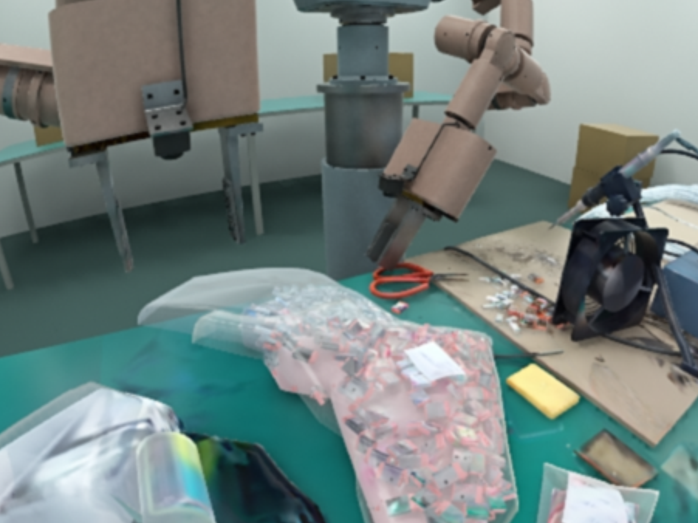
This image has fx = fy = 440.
Input: I want to know how far the orange scissors at x=378, y=271 is from the camera.
Output: 0.571 meters
Input: What's the depth of the work board at x=626, y=378 in this frame?
Output: 0.352 meters
Input: Depth reading at the point at x=616, y=369?
Output: 0.366 meters
